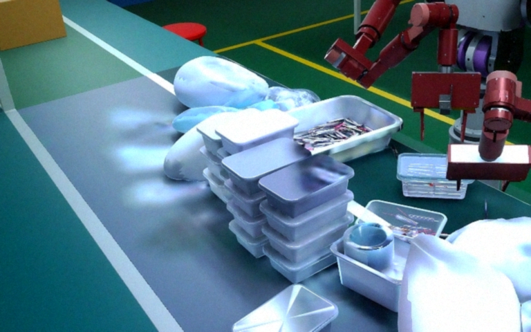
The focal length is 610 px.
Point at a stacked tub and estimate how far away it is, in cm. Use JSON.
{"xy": [283, 225], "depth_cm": 115.7}
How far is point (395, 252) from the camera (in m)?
1.214
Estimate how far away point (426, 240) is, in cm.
107.7
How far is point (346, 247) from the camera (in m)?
1.175
